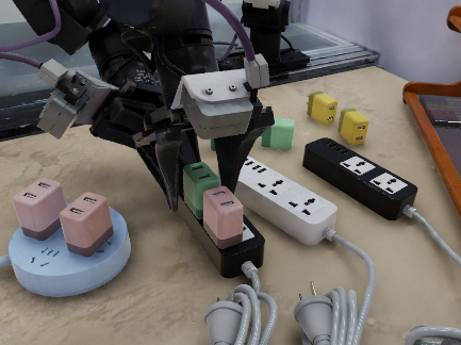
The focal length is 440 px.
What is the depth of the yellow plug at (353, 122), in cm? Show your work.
Real size ≈ 5.2 cm
Edges: (349, 142), (356, 109)
Apparent size = sqrt((356 - 349)^2 + (142 - 109)^2) = 34 px
Distance from the camera = focal length * real size / apparent size = 440 * 5.2 / 34 = 67.3 cm
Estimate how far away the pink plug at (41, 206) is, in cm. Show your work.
Real size ≈ 5.3 cm
Edges: (34, 183), (50, 236)
Apparent size = sqrt((50 - 34)^2 + (236 - 183)^2) = 55 px
Distance from the camera = focal length * real size / apparent size = 440 * 5.3 / 55 = 42.4 cm
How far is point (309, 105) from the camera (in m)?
0.731
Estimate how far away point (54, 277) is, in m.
0.389
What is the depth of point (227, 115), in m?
0.314
